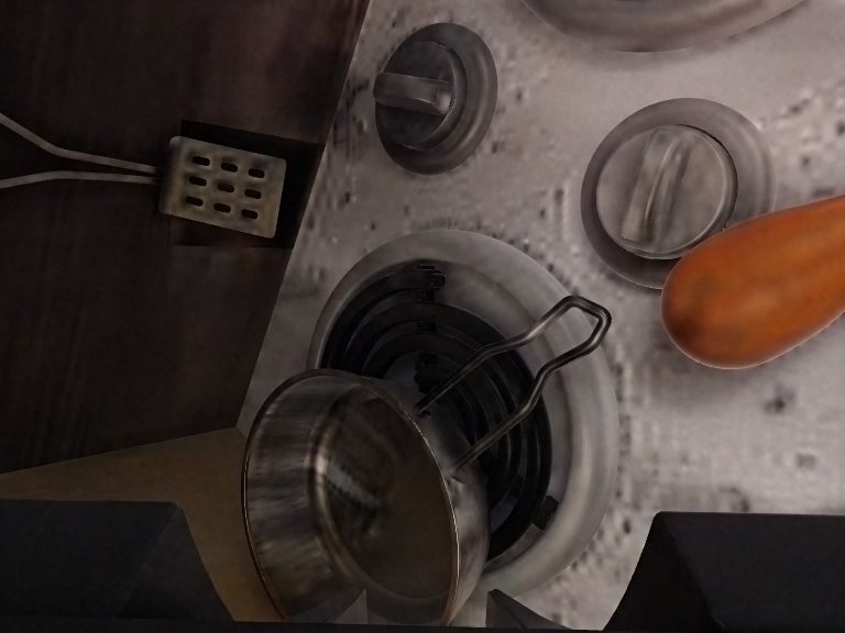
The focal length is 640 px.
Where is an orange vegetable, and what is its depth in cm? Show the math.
Location: (737, 312)
Opposite edges: (741, 222), (785, 352)
Size in pixels = √((785 − 741)² + (352 − 222)²) = 137 px
Physical size ≈ 3.2 cm
Distance = focal length × physical size ÷ size in pixels = 640 × 3.2 ÷ 137 = 14.9 cm
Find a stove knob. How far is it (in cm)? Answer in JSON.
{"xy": [657, 187], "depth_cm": 16.6}
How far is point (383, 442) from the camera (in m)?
0.231
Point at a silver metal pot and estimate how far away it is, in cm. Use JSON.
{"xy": [318, 478], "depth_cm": 25.2}
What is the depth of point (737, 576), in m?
0.043
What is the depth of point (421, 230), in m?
0.242
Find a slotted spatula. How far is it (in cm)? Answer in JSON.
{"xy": [177, 186], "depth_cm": 21.9}
